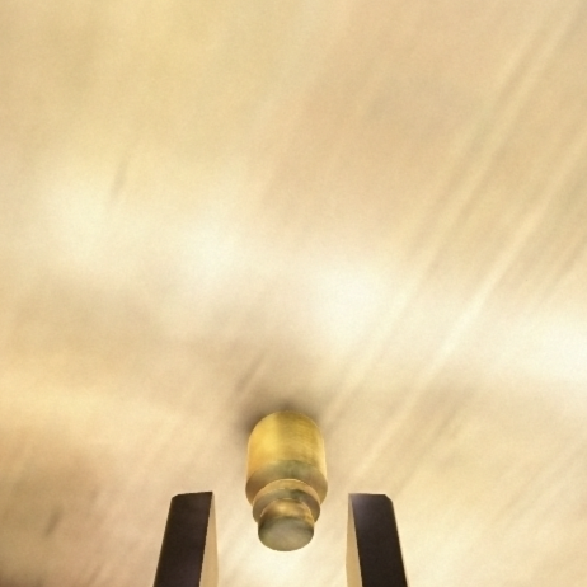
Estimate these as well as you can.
The gold stepped cylinder at pixel (289, 491) has a depth from the camera of 119 millimetres.
The z-distance from the camera to the spot at (482, 256) is 123 millimetres.
Between the spot at (234, 499) and the spot at (34, 334), the more distant from the lens is the spot at (234, 499).
When the spot at (506, 168) and the spot at (183, 418) are compared by distance to the camera, the closer is the spot at (506, 168).
The estimated depth of the spot at (320, 172) from the camera is 115 millimetres.
From the viewpoint of this photo, the spot at (286, 436) is 129 millimetres away.
